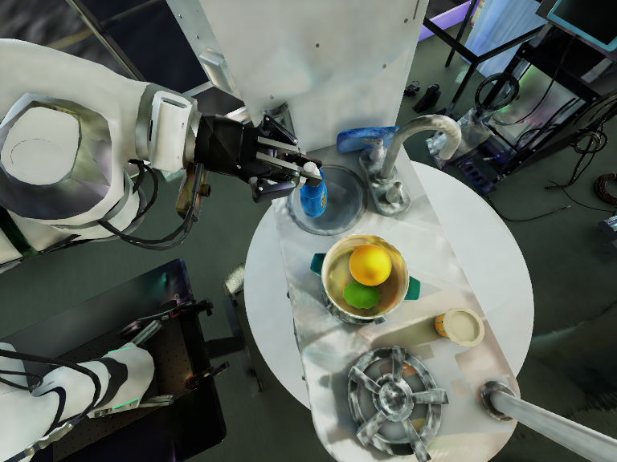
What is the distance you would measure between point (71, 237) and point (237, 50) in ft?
1.04

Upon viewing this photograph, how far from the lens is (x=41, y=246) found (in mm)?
283

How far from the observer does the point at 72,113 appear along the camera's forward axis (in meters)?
0.21

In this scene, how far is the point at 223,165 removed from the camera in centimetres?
30.0

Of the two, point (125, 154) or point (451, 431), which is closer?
point (125, 154)

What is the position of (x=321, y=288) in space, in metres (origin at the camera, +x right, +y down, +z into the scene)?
(0.023, 0.100, 0.409)

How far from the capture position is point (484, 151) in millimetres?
1612

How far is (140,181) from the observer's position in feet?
0.95

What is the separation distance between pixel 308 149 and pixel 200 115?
27.6 cm

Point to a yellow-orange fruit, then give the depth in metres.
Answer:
(377,265), 0.334 metres

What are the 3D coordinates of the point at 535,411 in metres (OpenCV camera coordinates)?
(0.252, 0.201, 0.261)

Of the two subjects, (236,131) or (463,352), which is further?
(463,352)

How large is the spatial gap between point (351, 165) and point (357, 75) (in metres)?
0.16

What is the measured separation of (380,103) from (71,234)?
523mm

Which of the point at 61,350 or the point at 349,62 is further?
the point at 61,350

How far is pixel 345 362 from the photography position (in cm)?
37.4

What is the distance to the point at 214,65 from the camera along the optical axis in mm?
621

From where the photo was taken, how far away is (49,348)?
0.82 meters
